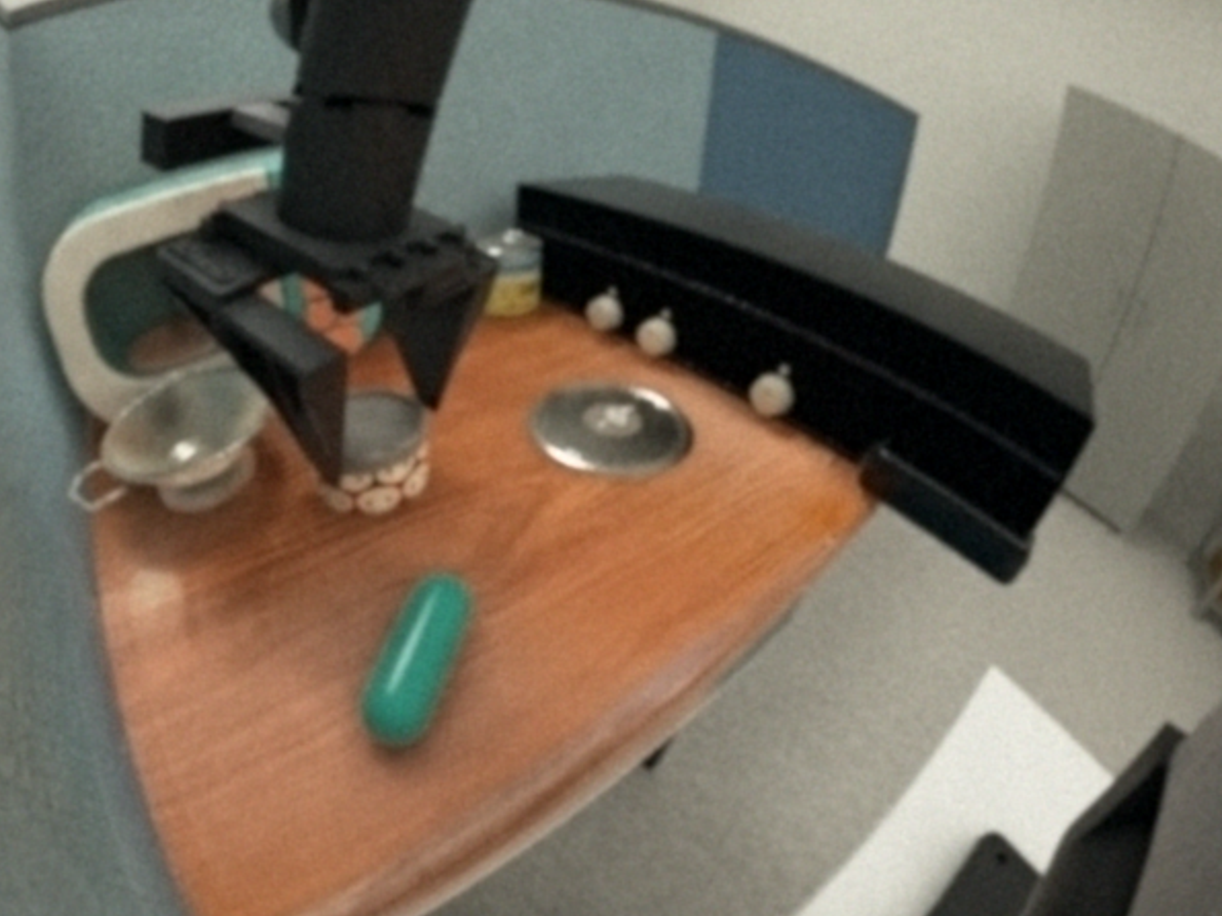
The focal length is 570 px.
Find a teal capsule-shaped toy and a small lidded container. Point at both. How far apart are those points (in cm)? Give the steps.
Teal capsule-shaped toy: pixel (403, 676), depth ≈ 17.7 cm
Small lidded container: pixel (348, 500), depth ≈ 26.6 cm
Offset across the image ≈ 7.5 cm
Depth offset = 26.6 - 17.7 = 8.9 cm
Distance = sqrt(offset across the image^2 + depth offset^2) = sqrt(7.5^2 + 8.9^2) = 11.6 cm
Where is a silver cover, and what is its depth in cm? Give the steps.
Location: (608, 417)
Edge pixels: (529, 430), (693, 430)
Size in the image = 693 - 529 = 164 px
Real size ≈ 10.0 cm
Distance from the camera = focal length * real size / size in the image = 570 * 10.0 / 164 = 34.8 cm
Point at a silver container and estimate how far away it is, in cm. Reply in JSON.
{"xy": [196, 440], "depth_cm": 29.2}
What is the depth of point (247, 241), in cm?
18.6
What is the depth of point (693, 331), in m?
0.385
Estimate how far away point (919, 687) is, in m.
1.063
